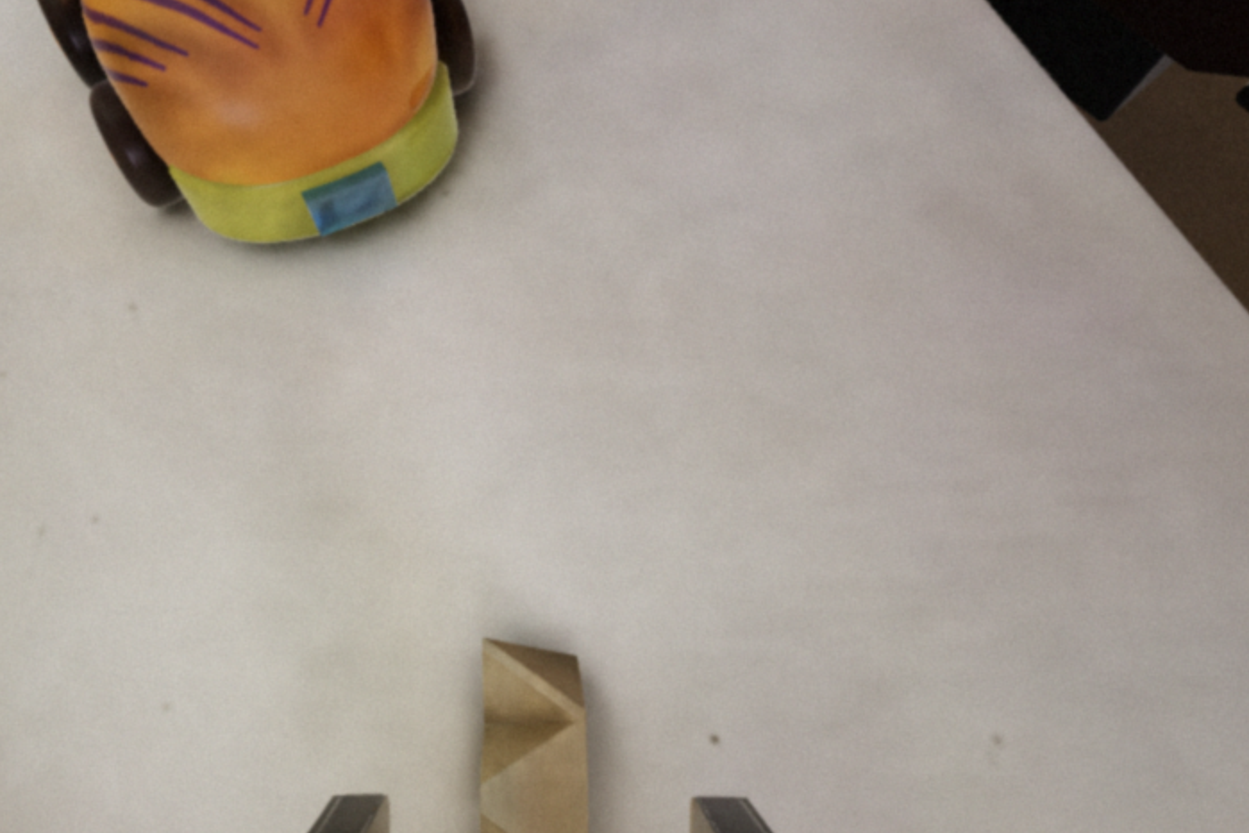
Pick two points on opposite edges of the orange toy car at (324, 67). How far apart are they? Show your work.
Physical span ~ 10.7 cm
Opposite edges: (71, 67), (476, 67)
Span in pixels = 476 - 71 = 405 px
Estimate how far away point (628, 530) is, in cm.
20.2
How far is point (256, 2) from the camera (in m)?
0.18
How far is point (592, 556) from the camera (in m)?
0.20
